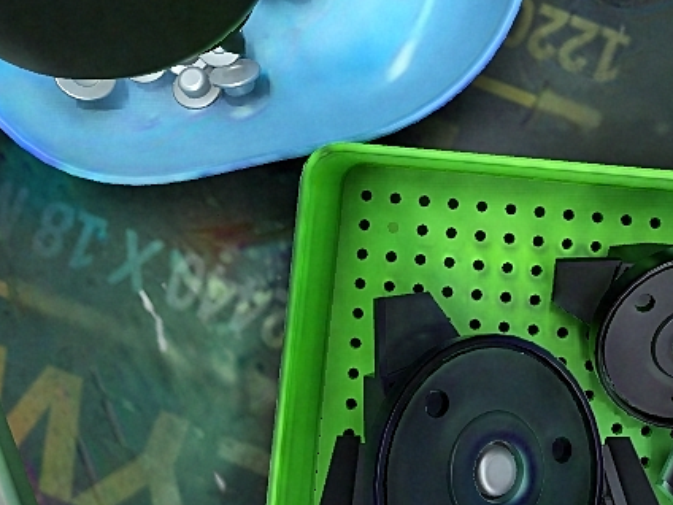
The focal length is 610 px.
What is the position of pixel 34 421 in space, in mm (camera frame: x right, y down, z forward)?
(-77, 43, 180)

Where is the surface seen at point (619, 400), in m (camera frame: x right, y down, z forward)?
(0.063, 0.033, 0.132)

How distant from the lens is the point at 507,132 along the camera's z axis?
0.157m

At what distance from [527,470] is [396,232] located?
6.5cm

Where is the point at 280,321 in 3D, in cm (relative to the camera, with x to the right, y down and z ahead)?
(-1.4, 1.8, 16.9)

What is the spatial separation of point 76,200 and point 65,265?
17 mm

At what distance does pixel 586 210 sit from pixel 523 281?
2.4 cm

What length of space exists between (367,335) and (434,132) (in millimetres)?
56

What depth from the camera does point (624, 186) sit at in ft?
0.459

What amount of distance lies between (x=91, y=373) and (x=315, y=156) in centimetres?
9.3

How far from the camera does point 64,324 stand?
177 millimetres

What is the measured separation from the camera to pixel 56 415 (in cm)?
17.9

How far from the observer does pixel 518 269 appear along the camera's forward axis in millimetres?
146

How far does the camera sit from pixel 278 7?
162 millimetres

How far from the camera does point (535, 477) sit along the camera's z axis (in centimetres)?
10.3

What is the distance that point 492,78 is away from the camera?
0.157 m

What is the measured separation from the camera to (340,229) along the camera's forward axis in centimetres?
15.1

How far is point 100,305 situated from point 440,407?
108mm
